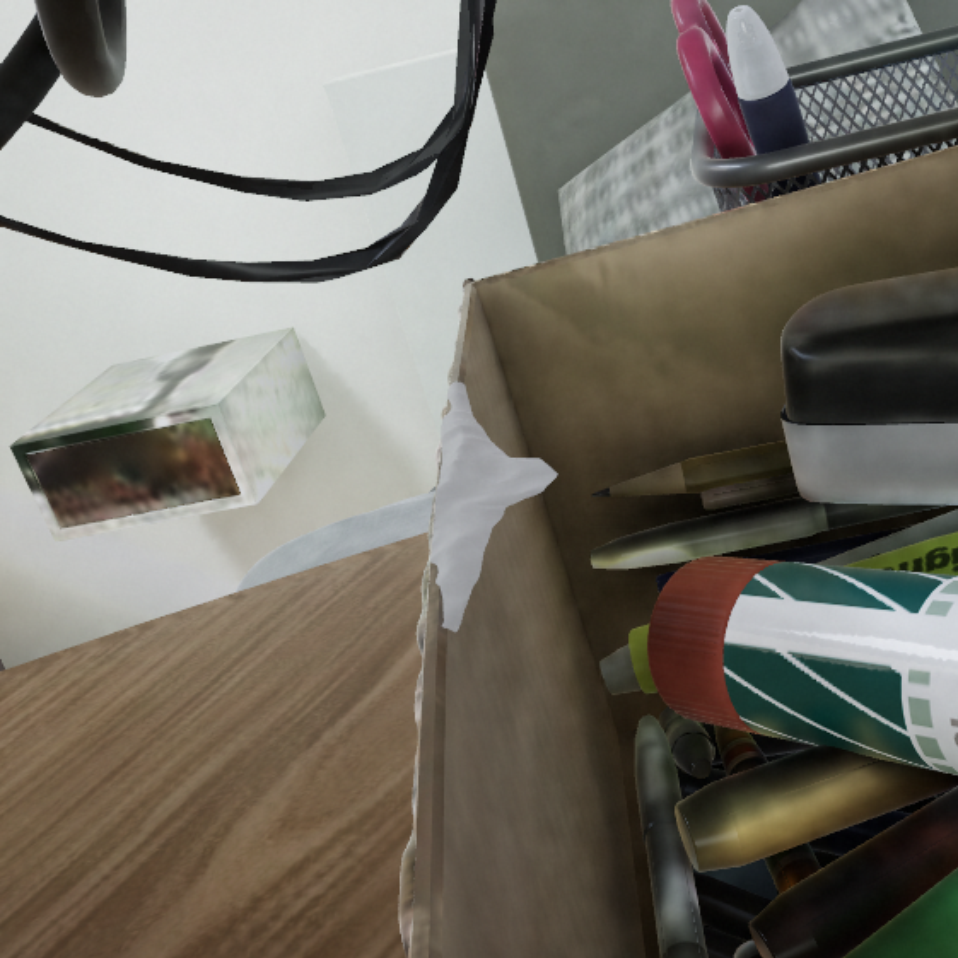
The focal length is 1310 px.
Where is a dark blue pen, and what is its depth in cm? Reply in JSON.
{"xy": [776, 118], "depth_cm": 26.3}
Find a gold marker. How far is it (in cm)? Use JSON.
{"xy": [755, 832], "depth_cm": 17.7}
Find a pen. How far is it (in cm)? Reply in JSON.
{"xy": [782, 518], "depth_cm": 24.4}
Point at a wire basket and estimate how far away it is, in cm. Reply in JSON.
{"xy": [837, 147], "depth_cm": 26.2}
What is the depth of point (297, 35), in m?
1.840
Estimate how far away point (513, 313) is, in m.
0.244
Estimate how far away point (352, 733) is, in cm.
32.3
